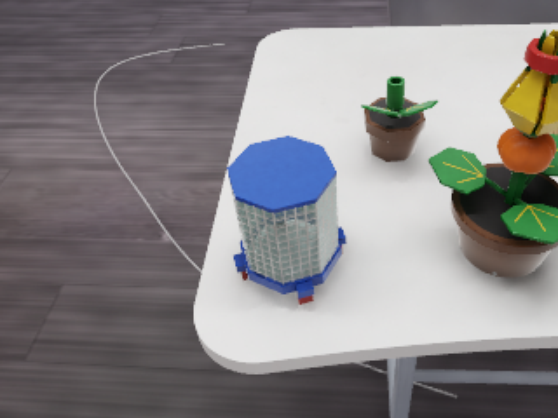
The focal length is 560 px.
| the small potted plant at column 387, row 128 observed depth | 48.0 cm. |
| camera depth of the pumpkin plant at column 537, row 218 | 35.1 cm. |
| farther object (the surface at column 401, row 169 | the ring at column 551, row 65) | The surface at column 401, row 169. |
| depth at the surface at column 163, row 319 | 121.7 cm. |
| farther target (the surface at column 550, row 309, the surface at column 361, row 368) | The surface at column 361, row 368. |
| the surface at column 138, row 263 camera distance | 133.1 cm. |
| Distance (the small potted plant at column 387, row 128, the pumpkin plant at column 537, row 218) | 16.6 cm. |
